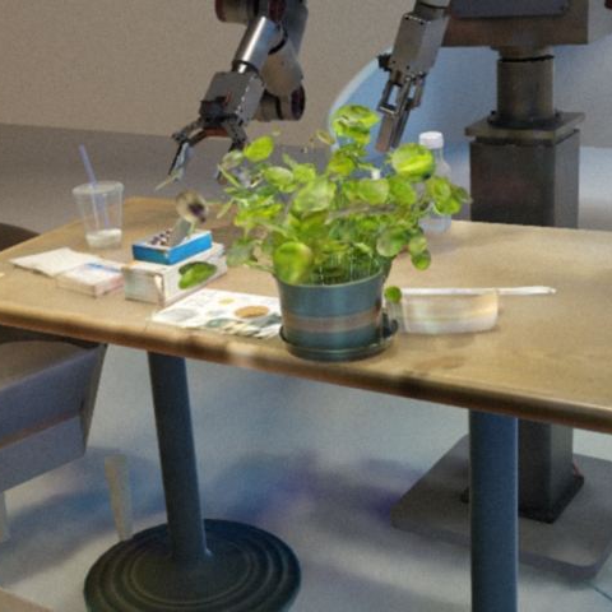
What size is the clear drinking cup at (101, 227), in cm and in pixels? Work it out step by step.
Physical span: about 9.8 cm
Endpoints: (98, 197), (104, 249)
Span in pixels = sqrt((104 - 98)^2 + (249 - 197)^2) = 52 px
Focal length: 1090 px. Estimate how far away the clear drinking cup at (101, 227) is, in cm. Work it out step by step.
Depth = focal length * physical span / span in pixels = 1090 * 9.8 / 52 = 205.4 cm
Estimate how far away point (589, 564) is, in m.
2.01
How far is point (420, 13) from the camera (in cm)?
157.1
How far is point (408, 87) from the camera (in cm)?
161.9
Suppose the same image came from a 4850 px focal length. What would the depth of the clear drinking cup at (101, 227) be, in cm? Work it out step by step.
Depth = focal length * physical span / span in pixels = 4850 * 9.8 / 52 = 914.0 cm
